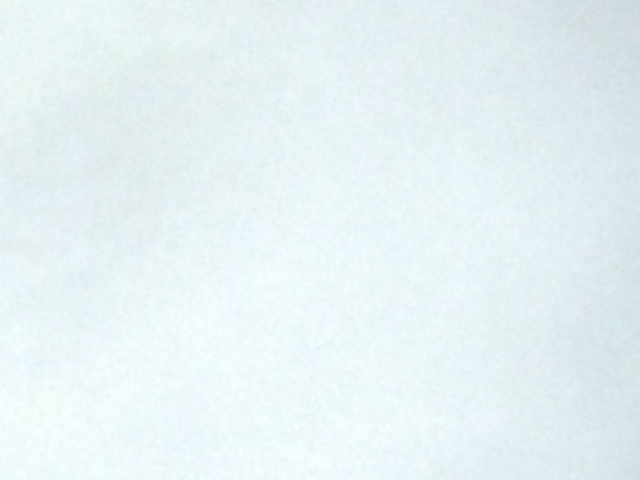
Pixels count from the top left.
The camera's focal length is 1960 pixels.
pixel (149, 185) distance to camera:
29.2 centimeters
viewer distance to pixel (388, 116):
29.3 centimeters
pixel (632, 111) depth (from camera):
29.5 centimeters
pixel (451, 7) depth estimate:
29.3 centimeters
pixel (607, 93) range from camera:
29.4 centimeters
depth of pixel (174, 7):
29.1 centimeters
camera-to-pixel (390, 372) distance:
29.4 centimeters
